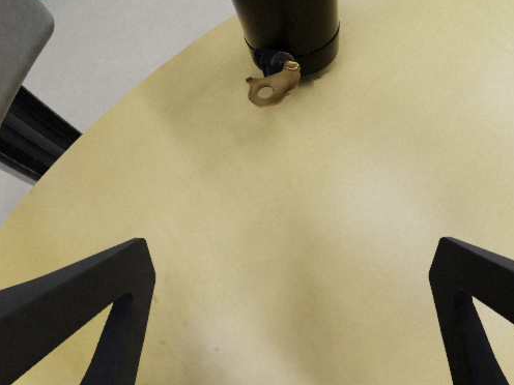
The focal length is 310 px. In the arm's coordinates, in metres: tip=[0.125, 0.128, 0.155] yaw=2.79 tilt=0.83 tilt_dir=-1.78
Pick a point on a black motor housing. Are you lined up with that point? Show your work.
Black motor housing: at (288, 25)
Where the gripper would land if lowered vertically: (313, 280)
Offset right in the image: about -0.004 m
Offset up in the image: about 0.124 m
Image right, in the arm's axes = (cos(yaw), sin(yaw)) = (cos(2.79), sin(2.79)) = (-0.939, 0.344)
Image up, in the arm's axes = (-sin(yaw), cos(yaw)) = (-0.344, -0.939)
Move = offset right * image right + offset up * image up = -0.004 * (-0.939, 0.344) + 0.124 * (-0.344, -0.939) = (-0.039, -0.118) m
Target = tip + move = (0.125, 0.128) + (-0.039, -0.118) = (0.086, 0.010) m
Distance to move = sqrt((-0.039)^2 + (-0.118)^2) = 0.124 m
Lined up (within 0.02 m)? 0.124 >= 0.02, so no
